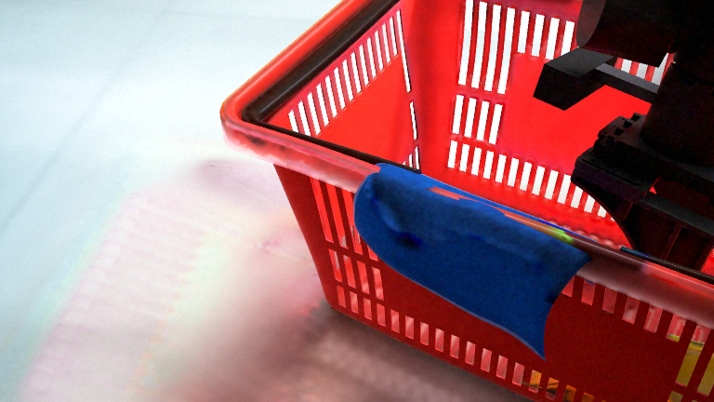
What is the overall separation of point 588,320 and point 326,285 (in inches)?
10.19

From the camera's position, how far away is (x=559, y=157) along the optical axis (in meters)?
0.78

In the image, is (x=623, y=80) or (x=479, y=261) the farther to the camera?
(x=623, y=80)

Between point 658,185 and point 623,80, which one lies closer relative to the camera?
point 623,80

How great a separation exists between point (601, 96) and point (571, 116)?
0.04m

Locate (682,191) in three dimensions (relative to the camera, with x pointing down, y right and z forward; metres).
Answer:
(-0.007, 0.247, 0.569)

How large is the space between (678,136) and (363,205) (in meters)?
0.21

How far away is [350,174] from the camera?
1.660 ft

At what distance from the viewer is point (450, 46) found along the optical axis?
77.2cm

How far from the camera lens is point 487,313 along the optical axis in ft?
1.60

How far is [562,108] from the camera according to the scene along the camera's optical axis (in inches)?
20.36

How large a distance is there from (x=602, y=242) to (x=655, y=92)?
0.30 m

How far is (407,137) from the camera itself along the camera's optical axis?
2.622 ft

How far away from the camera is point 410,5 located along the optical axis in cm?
74.3

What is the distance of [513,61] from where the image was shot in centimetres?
74.6

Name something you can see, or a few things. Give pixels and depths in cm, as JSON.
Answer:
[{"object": "blue cloth", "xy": [483, 277], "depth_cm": 47.2}]

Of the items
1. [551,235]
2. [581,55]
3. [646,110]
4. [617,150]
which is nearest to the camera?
[551,235]

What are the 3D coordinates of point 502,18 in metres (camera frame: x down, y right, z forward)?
(-0.177, 0.141, 0.727)
